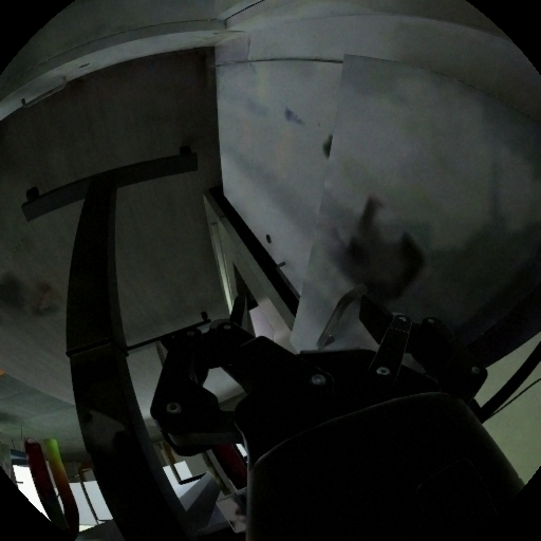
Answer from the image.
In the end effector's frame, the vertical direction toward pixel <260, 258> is down.
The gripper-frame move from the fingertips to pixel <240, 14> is 0.062 m to the left, 0.358 m up and 0.122 m forward.
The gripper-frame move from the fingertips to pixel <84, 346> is 0.254 m to the left, 0.078 m down and 0.020 m forward.
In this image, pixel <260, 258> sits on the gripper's left.
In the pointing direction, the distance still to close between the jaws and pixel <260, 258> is 0.397 m.
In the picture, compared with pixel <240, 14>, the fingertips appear lower.
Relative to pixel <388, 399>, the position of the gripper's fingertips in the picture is higher.
